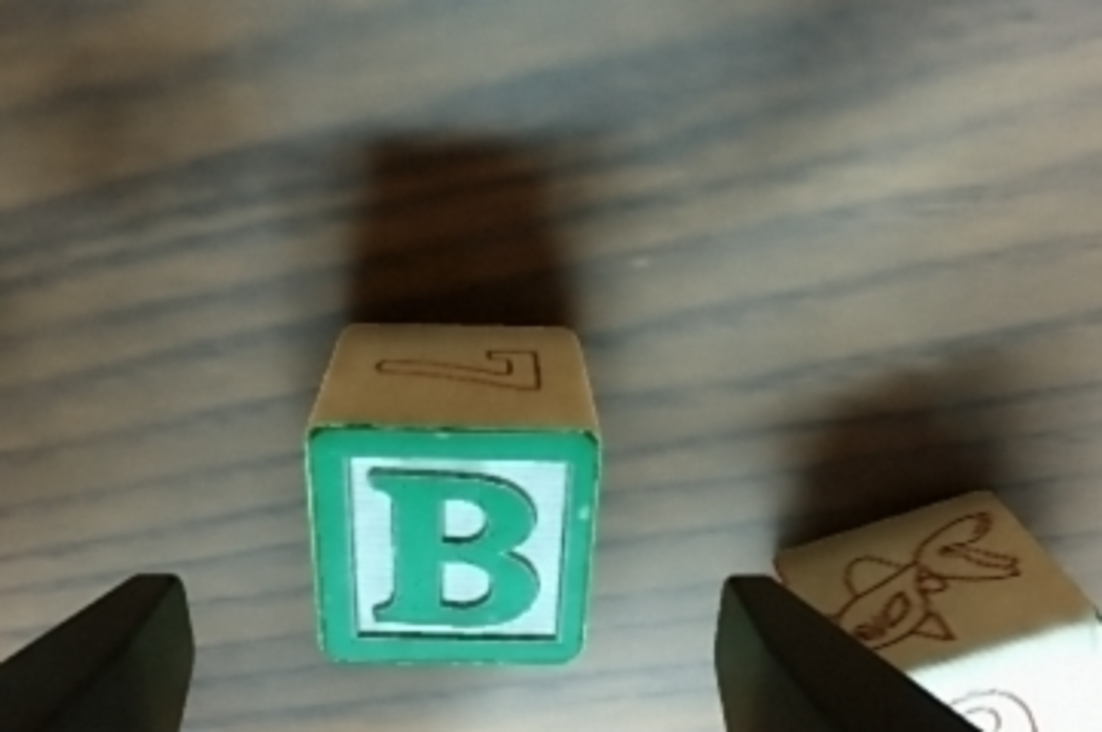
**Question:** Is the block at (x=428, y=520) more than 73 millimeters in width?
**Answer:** No.

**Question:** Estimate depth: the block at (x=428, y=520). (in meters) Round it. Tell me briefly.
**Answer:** The block at (x=428, y=520) appears at a camera distance of 0.10 meters.

